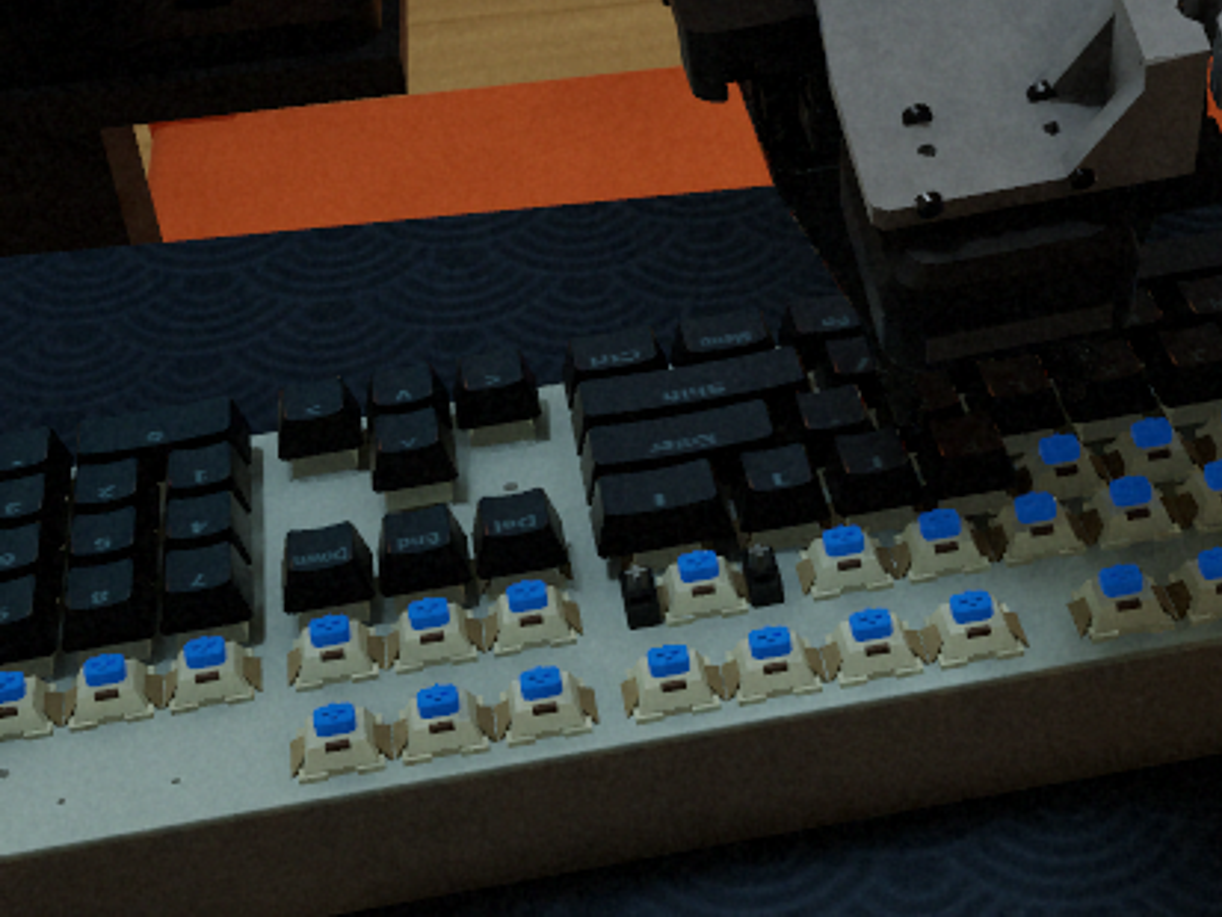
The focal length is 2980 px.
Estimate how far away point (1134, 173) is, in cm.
45.9
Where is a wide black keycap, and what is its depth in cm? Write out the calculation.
Position in the image: (625, 510)
Edges: (591, 520), (727, 496)
Size in pixels = √((727 − 591)² + (520 − 496)²) = 138 px
Real size ≈ 2.8 cm
Distance = focal length × real size / size in pixels = 2980 × 2.8 / 138 = 60.5 cm
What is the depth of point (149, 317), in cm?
70.0
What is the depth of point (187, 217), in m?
1.322
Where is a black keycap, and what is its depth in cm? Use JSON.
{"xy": [954, 462], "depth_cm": 58.1}
